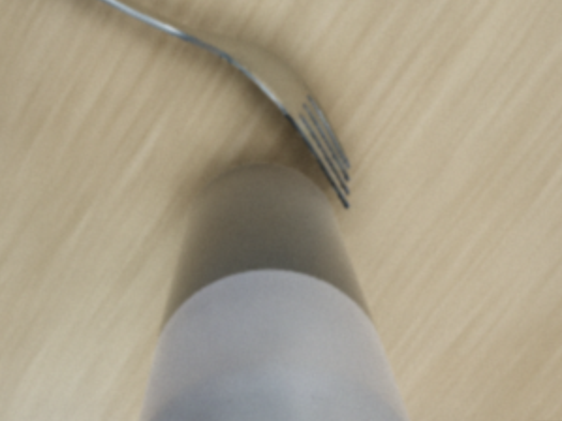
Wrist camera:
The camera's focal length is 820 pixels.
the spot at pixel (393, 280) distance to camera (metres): 0.264
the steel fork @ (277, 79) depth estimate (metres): 0.230
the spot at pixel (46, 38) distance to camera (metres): 0.241
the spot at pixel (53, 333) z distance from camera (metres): 0.266
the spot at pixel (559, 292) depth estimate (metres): 0.266
